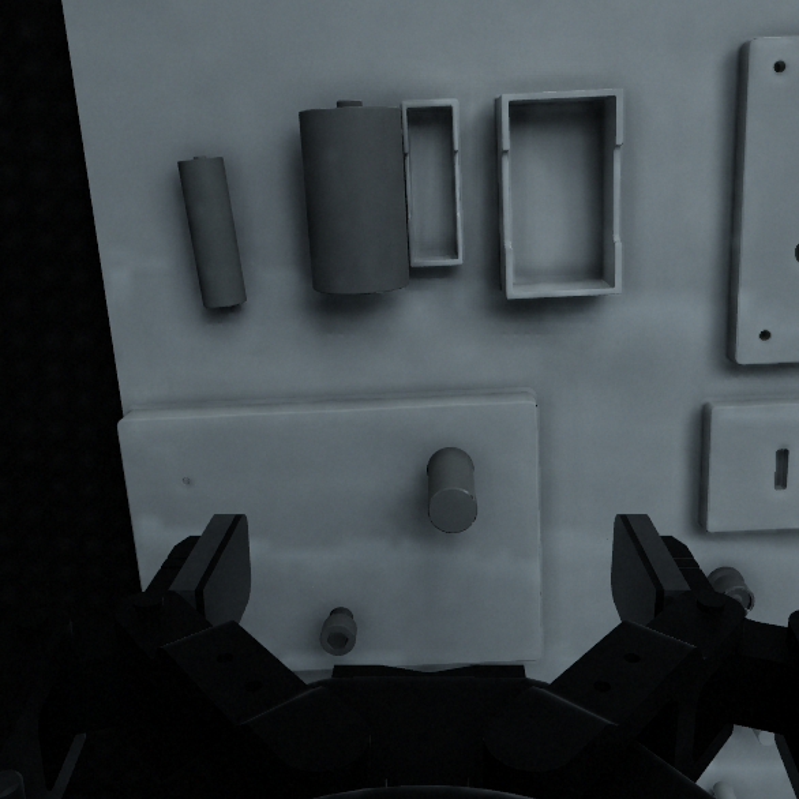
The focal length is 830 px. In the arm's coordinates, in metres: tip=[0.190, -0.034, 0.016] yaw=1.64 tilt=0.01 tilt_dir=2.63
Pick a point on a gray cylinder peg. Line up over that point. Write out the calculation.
Gray cylinder peg: pixel (453, 473)
Spot straight below the gripper: (432, 414)
Error right in the image ~ 0.007 m
Error up in the image ~ -0.013 m
Image right, in the arm's axes = (cos(yaw), sin(yaw)) = (cos(1.64), sin(1.64)) = (-0.069, 0.998)
Image up, in the arm's axes = (-sin(yaw), cos(yaw)) = (-0.998, -0.069)
Move = error right * image right + error up * image up = 0.007 * (-0.069, 0.998) + (-0.013) * (-0.998, -0.069) = (0.012, 0.008) m
Target = tip + move = (0.190, -0.034) + (0.012, 0.008) = (0.202, -0.026) m
Distance to move = sqrt(0.012**2 + 0.008**2) = 0.014 m
Already lined up (within 0.02 m)? 0.014 < 0.02, so yes
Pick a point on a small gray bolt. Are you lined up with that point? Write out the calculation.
Small gray bolt: pixel (337, 636)
Spot straight below the gripper: (432, 414)
Error right in the image ~ -0.036 m
Error up in the image ~ -0.083 m
Image right, in the arm's axes = (cos(yaw), sin(yaw)) = (cos(1.64), sin(1.64)) = (-0.069, 0.998)
Image up, in the arm's axes = (-sin(yaw), cos(yaw)) = (-0.998, -0.069)
Move = error right * image right + error up * image up = -0.036 * (-0.069, 0.998) + (-0.083) * (-0.998, -0.069) = (0.085, -0.030) m
Target = tip + move = (0.190, -0.034) + (0.085, -0.030) = (0.275, -0.064) m
Distance to move = sqrt(0.085**2 + (-0.030)**2) = 0.090 m
Lined up (within 0.02 m)? 0.090 >= 0.02, so no
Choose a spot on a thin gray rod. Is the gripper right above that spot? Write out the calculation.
Thin gray rod: pixel (216, 222)
Spot straight below the gripper: (432, 414)
Error right in the image ~ -0.072 m
Error up in the image ~ 0.068 m
Image right, in the arm's axes = (cos(yaw), sin(yaw)) = (cos(1.64), sin(1.64)) = (-0.069, 0.998)
Image up, in the arm's axes = (-sin(yaw), cos(yaw)) = (-0.998, -0.069)
Move = error right * image right + error up * image up = -0.072 * (-0.069, 0.998) + 0.068 * (-0.998, -0.069) = (-0.063, -0.077) m
Target = tip + move = (0.190, -0.034) + (-0.063, -0.077) = (0.127, -0.111) m
Distance to move = sqrt((-0.063)**2 + (-0.077)**2) = 0.099 m
Lined up (within 0.02 m)? 0.099 >= 0.02, so no
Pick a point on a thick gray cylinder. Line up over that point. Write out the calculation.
Thick gray cylinder: pixel (349, 239)
Spot straight below the gripper: (432, 414)
Error right in the image ~ -0.026 m
Error up in the image ~ 0.064 m
Image right, in the arm's axes = (cos(yaw), sin(yaw)) = (cos(1.64), sin(1.64)) = (-0.069, 0.998)
Image up, in the arm's axes = (-sin(yaw), cos(yaw)) = (-0.998, -0.069)
Move = error right * image right + error up * image up = -0.026 * (-0.069, 0.998) + 0.064 * (-0.998, -0.069) = (-0.062, -0.030) m
Target = tip + move = (0.190, -0.034) + (-0.062, -0.030) = (0.128, -0.064) m
Distance to move = sqrt((-0.062)**2 + (-0.030)**2) = 0.069 m
Already lined up (within 0.02 m)? 0.069 >= 0.02, so no
